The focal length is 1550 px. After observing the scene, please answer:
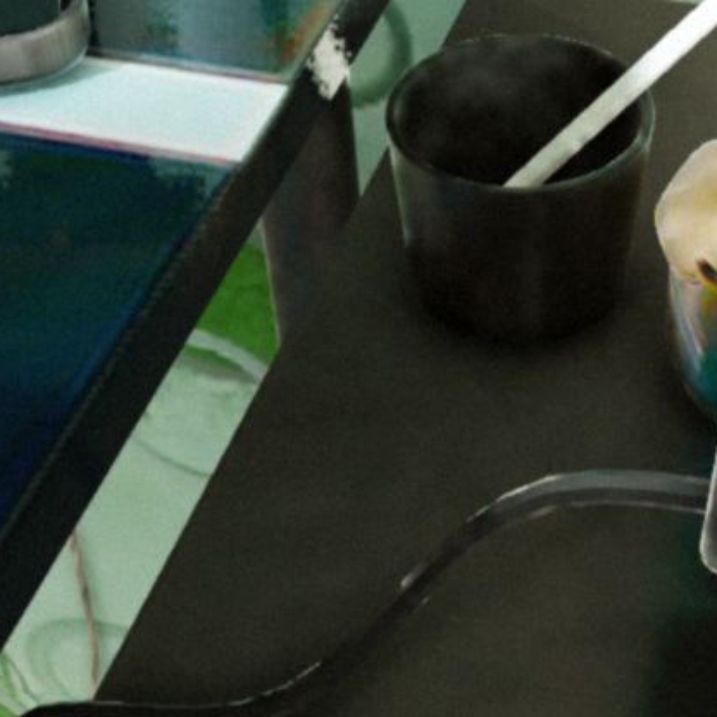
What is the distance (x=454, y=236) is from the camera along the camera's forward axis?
0.372 meters

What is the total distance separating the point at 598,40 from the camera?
1.610 feet

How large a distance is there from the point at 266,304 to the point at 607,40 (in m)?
0.251

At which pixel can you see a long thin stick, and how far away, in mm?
(698, 18), 367 mm

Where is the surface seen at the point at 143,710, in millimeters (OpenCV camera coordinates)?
(-44, 72, 318)

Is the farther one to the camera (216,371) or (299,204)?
(216,371)

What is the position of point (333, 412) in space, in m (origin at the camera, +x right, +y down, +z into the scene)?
(-0.006, 0.013, 0.384)

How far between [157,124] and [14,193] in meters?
0.028

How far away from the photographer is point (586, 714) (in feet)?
1.046

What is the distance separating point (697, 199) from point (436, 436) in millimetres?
84

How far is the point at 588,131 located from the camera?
382 mm

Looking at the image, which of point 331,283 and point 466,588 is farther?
point 331,283

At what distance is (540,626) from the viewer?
0.335 m

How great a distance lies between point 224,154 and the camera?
260mm

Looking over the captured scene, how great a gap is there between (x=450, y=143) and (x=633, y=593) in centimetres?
13.7

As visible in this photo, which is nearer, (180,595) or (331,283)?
(180,595)

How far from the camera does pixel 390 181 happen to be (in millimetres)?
447

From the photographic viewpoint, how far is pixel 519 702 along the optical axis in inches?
12.68
